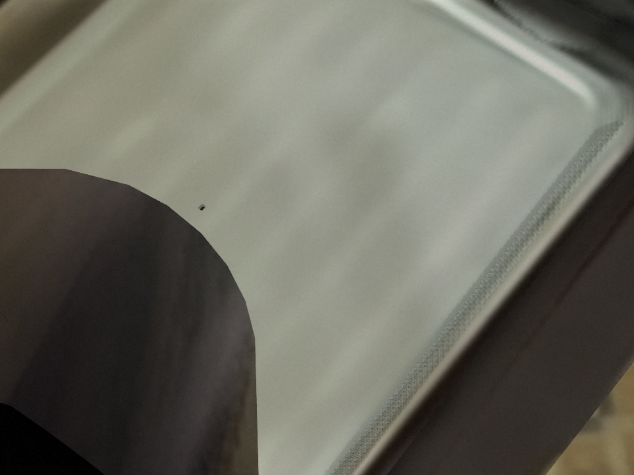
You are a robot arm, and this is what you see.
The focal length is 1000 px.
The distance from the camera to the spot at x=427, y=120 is 284 millimetres.
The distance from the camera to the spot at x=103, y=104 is 290 millimetres.
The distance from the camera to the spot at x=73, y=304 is 21 millimetres.
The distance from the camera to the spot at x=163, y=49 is 297 millimetres.
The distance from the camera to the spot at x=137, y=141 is 285 millimetres.
